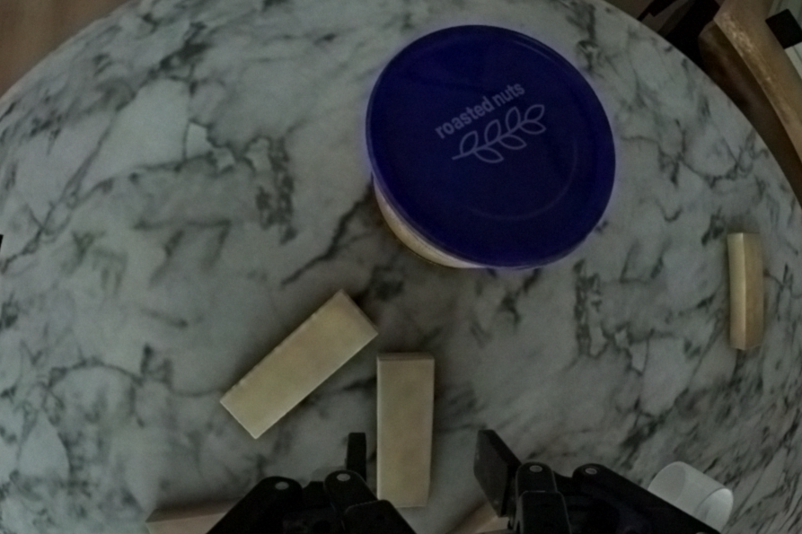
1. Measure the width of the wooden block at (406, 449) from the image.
26 mm
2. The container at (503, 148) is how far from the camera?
118 mm
